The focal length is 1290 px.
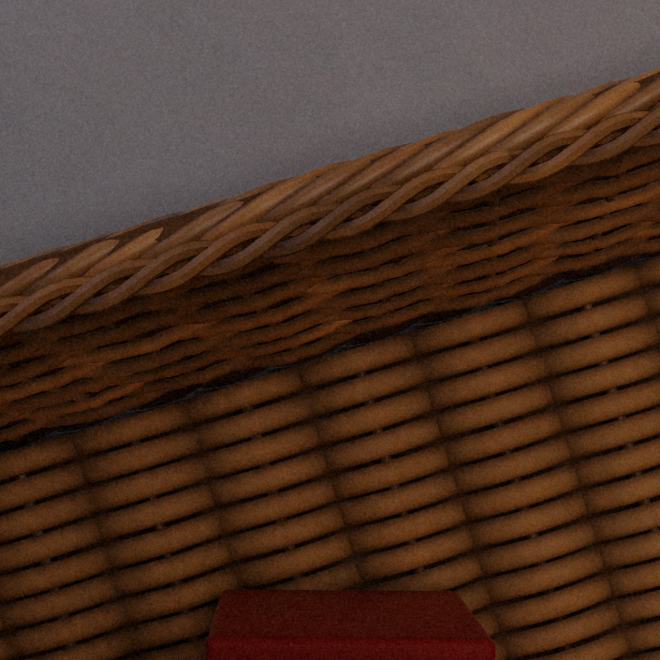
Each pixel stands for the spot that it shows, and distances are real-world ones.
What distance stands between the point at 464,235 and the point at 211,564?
0.287 ft

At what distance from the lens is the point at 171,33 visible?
280 mm

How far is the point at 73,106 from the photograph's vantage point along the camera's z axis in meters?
0.28

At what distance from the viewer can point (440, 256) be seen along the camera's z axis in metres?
0.25

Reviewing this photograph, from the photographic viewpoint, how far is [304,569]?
0.27 m

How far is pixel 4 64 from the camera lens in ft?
0.92

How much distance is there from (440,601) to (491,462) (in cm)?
3.3

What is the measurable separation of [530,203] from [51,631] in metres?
0.13

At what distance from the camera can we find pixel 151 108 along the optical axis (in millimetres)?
280

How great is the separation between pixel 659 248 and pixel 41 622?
0.15 meters

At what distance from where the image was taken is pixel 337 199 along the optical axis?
0.21m

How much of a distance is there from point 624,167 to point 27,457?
13.3cm

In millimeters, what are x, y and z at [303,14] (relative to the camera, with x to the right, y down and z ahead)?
(-6, -68, 282)

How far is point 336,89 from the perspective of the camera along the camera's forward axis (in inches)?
11.08

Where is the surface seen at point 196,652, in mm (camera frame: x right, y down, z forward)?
(-28, 67, 267)

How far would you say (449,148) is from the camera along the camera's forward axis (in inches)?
8.46

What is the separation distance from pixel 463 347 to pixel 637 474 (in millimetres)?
45

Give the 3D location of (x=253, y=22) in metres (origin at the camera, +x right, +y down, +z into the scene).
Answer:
(-0.017, -0.067, 0.281)
